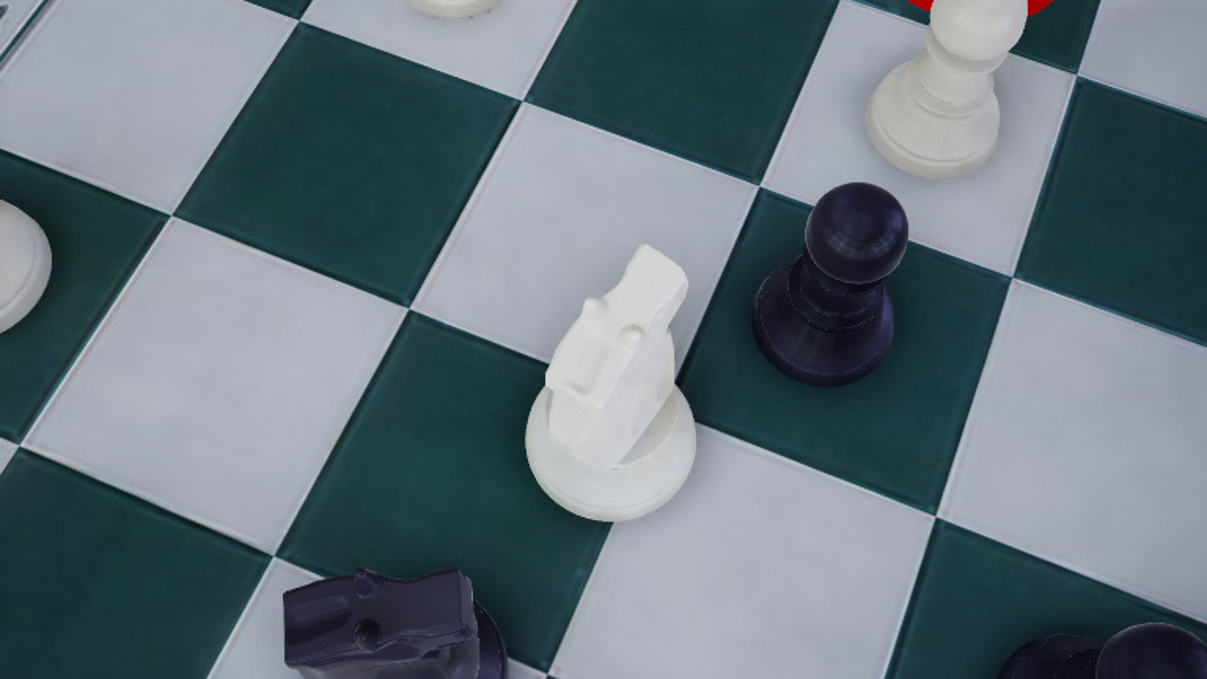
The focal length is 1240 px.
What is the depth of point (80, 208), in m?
0.182
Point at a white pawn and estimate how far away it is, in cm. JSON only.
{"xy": [920, 101], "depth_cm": 17.7}
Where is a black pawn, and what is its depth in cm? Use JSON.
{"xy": [829, 289], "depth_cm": 15.5}
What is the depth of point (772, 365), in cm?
17.2
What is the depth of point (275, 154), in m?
0.186
